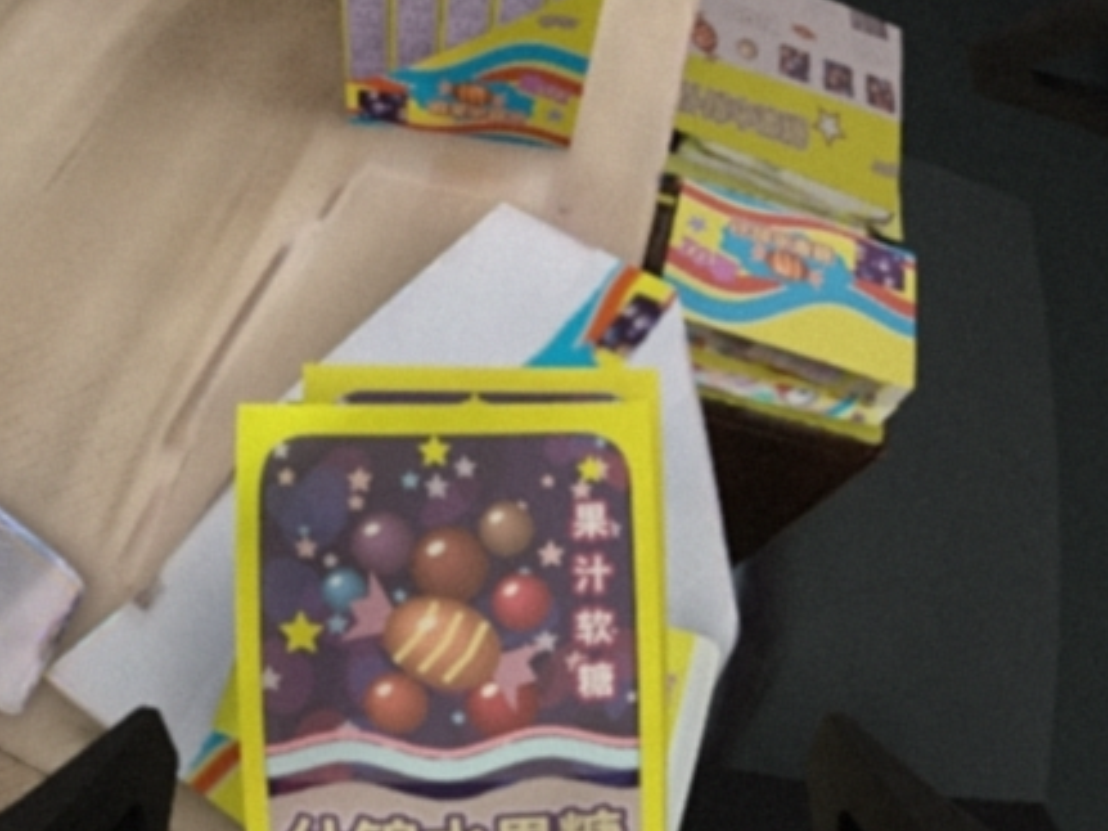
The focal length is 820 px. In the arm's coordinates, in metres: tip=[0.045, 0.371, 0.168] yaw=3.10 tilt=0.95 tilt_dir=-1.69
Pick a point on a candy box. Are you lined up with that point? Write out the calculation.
Candy box: at (366, 662)
Spot straight below the gripper: (466, 755)
Gap right in the image ≈ -0.023 m
Gap up in the image ≈ 0.020 m
Image right, in the arm's axes = (cos(yaw), sin(yaw)) = (cos(3.10), sin(3.10)) = (-0.999, 0.042)
Image up, in the arm's axes = (-sin(yaw), cos(yaw)) = (-0.042, -0.999)
Move = gap right × image right + gap up × image up = -0.023 × (-0.999, 0.042) + 0.020 × (-0.042, -0.999) = (0.022, -0.021) m
Goal = tip + move = (0.045, 0.371) + (0.022, -0.021) = (0.067, 0.350) m
Length of the move = √(0.022² + (-0.021)²) = 0.030 m
Lined up (within 0.02 m)? 0.030 ≥ 0.02, so no
